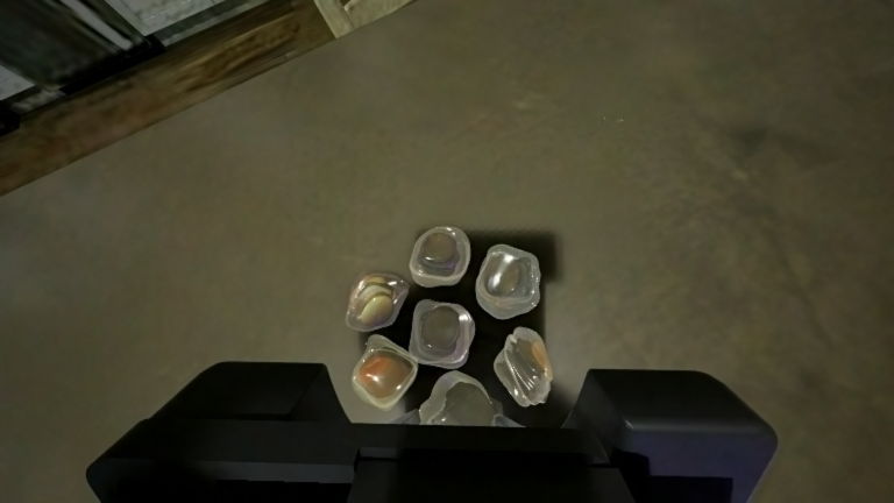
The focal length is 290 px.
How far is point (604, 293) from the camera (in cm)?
20.2
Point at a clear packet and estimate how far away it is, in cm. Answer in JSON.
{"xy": [432, 324], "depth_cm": 18.0}
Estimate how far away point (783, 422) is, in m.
0.171
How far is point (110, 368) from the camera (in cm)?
22.8
